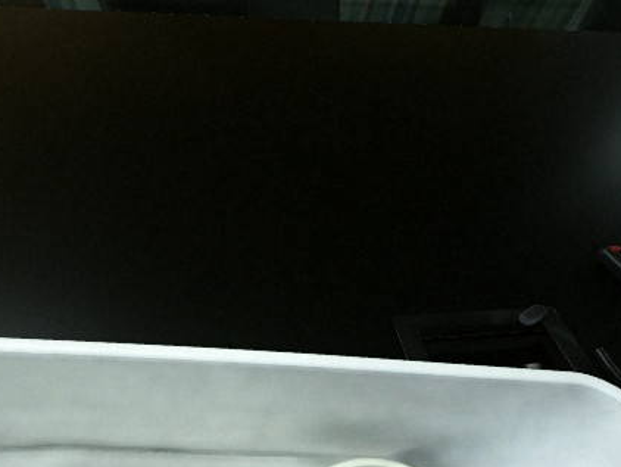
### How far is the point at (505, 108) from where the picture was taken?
560mm

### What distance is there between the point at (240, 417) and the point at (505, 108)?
558mm

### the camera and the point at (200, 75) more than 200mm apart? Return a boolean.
true

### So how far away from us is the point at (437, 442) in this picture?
174mm

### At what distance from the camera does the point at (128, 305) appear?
278mm

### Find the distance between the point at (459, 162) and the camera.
466mm

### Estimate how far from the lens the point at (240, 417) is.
139mm

